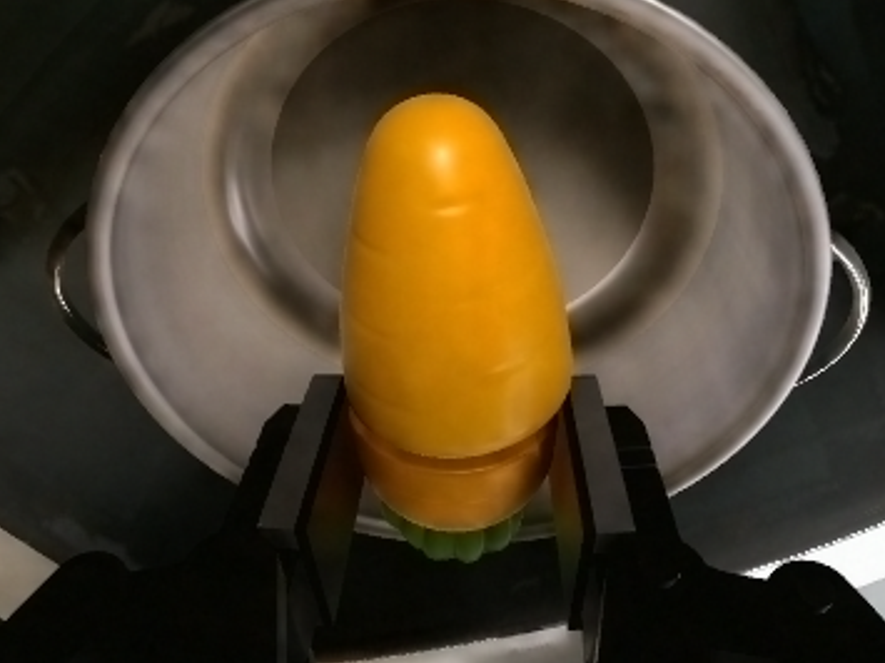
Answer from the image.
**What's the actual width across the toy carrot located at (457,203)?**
2.9 centimetres

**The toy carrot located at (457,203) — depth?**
7.5 centimetres

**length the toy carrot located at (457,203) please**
4.9 centimetres

